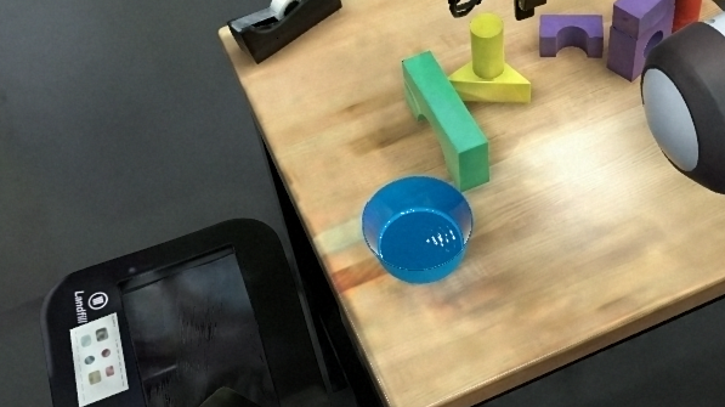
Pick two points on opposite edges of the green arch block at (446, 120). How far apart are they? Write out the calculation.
Real size ~ 16.9 cm
Edge pixels: (409, 58), (484, 183)
Size in the image = sqrt((484 - 409)**2 + (183 - 58)**2) = 146 px
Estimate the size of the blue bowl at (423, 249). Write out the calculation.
Real size ~ 11.9 cm
Edge pixels: (380, 188), (457, 266)
Size in the image = sqrt((457 - 380)**2 + (266 - 188)**2) = 110 px
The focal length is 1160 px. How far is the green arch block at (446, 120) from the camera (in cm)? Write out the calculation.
Depth = focal length * real size / size in the image = 1160 * 16.9 / 146 = 134.3 cm
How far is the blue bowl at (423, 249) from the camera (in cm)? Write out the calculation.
Depth = focal length * real size / size in the image = 1160 * 11.9 / 110 = 125.5 cm
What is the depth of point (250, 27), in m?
1.45
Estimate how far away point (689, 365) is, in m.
2.18
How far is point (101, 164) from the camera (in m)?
2.68
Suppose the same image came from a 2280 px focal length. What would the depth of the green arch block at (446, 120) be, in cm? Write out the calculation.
Depth = focal length * real size / size in the image = 2280 * 16.9 / 146 = 263.9 cm
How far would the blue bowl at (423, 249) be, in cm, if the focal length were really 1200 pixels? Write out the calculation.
Depth = focal length * real size / size in the image = 1200 * 11.9 / 110 = 129.8 cm
